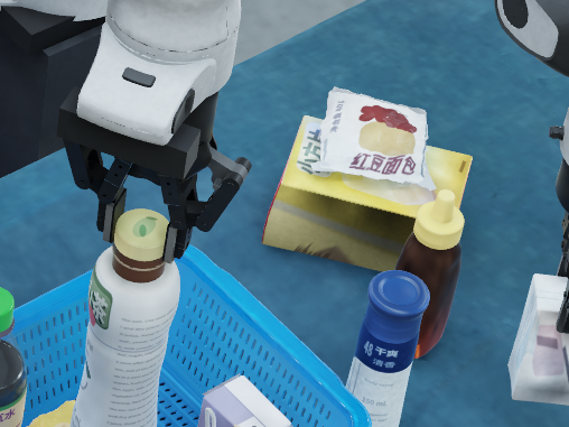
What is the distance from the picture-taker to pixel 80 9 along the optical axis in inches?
105.11

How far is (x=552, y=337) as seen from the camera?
7.390 feet

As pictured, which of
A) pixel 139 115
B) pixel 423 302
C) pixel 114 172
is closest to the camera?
pixel 139 115

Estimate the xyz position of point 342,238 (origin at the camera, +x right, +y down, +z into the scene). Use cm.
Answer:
(5.0, 2.2, 250.3)

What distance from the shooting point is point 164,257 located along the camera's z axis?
2020 mm

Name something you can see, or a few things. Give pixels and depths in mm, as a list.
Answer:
- white drink bottle [128,355]: 2071 mm

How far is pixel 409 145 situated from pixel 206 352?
10.90 inches

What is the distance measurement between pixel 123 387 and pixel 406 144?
1.620 ft

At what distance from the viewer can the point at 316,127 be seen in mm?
2533

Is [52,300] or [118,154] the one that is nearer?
[118,154]

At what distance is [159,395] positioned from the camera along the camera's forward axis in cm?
238.0

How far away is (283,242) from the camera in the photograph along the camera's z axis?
251.9cm

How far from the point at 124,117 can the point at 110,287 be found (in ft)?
0.738

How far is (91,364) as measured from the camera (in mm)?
2097

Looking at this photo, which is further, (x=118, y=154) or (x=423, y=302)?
(x=423, y=302)

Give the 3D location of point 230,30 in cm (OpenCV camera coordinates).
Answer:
(-3.5, -11.9, 186.8)

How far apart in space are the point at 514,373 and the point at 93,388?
14.95 inches

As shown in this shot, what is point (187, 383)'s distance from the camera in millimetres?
2390
